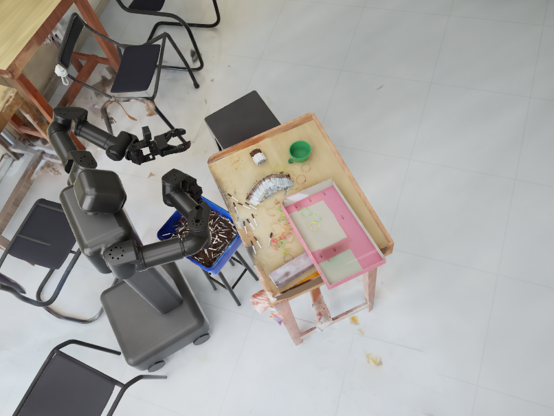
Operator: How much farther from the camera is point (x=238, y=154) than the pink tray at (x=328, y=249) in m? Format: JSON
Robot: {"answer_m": 0.32}
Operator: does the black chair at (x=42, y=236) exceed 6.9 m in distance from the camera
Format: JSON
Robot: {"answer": false}
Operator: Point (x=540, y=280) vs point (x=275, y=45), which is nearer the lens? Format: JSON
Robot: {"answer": "point (x=540, y=280)"}
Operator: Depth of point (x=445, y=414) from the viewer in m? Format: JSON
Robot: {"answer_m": 2.46}
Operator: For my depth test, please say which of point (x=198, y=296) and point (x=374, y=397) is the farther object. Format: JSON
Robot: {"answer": "point (x=198, y=296)"}
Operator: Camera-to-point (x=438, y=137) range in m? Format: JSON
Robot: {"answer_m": 3.17}
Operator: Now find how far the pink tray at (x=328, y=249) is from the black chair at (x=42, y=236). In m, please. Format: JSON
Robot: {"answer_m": 1.66}
